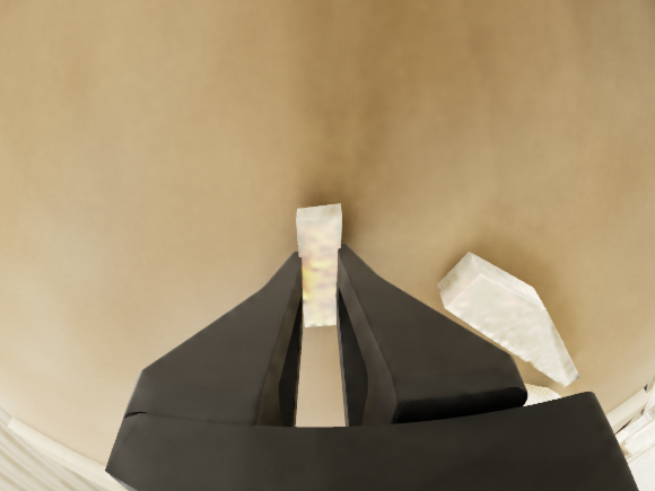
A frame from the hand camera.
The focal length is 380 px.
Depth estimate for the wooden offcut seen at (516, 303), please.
13.0 cm
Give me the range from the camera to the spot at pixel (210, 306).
14.6 cm
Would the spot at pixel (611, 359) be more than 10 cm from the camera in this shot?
Yes
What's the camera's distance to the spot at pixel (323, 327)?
15.3 cm
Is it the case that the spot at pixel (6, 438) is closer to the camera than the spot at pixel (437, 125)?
No
